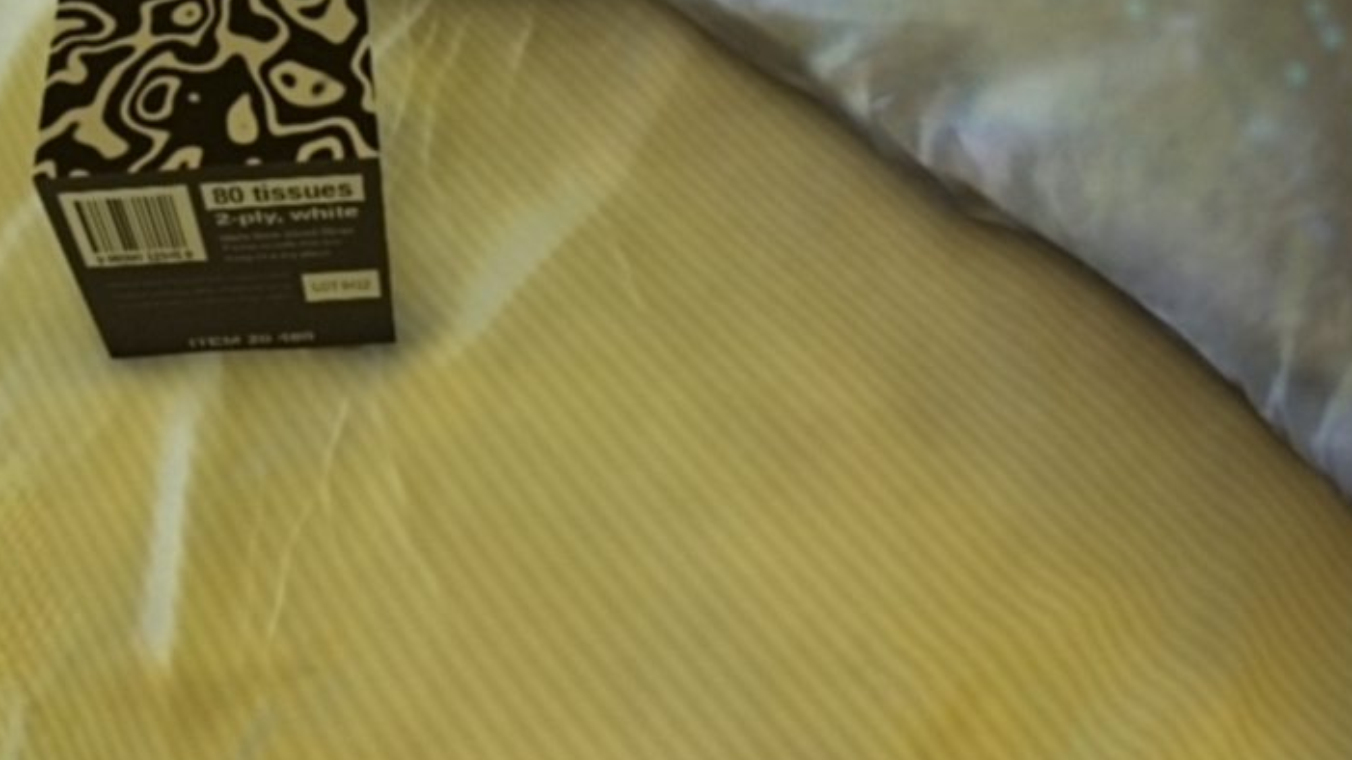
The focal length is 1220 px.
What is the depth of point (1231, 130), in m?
0.41
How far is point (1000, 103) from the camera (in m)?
0.47
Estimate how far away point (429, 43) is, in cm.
54.1
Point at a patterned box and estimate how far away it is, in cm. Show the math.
Pixel: (265, 180)
Opposite edges: (36, 150), (377, 120)
Size in pixels = √((377 − 36)² + (150 − 120)²) = 342 px
Actual size ≈ 11.1 cm
Distance from the camera = focal length × actual size ÷ size in pixels = 1220 × 11.1 ÷ 342 = 39.6 cm
